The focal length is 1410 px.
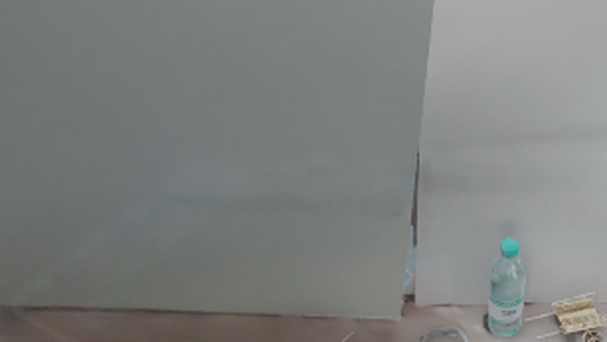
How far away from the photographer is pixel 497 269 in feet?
8.022

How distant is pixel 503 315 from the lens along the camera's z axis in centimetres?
250.0

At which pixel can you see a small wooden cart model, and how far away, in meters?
[566,311], 2.545 meters

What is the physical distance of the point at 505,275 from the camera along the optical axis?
8.001 feet

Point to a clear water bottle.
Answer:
[515, 279]

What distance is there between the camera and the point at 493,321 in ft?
8.291

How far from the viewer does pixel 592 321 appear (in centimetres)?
251.3

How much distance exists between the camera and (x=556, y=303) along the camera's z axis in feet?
8.315
